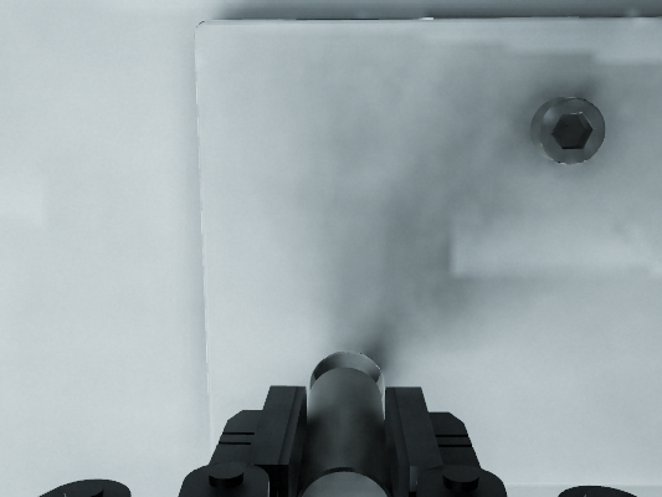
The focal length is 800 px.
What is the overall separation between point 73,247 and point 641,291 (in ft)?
0.430

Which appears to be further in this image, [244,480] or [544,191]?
[544,191]

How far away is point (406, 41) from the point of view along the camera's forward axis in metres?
0.168

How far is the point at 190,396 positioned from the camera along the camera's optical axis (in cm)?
19.9

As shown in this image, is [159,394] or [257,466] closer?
[257,466]

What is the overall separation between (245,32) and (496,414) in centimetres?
10.1

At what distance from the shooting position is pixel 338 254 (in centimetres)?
17.8

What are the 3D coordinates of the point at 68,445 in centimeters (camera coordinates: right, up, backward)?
(-6.6, -5.0, -20.2)

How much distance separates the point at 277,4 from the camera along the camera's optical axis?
0.180 meters

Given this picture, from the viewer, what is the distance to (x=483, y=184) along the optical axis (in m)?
0.174

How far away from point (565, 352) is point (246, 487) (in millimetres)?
97

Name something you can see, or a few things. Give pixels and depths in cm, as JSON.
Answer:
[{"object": "small gray bolt", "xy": [566, 139], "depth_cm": 16.1}]

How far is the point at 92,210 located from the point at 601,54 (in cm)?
11.9

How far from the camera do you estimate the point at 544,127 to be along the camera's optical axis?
6.15 inches

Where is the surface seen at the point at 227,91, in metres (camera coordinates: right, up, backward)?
(-0.022, 0.033, -0.171)

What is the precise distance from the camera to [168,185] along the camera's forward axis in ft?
0.618

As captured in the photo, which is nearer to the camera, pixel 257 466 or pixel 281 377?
pixel 257 466

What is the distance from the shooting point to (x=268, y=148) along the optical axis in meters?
0.173
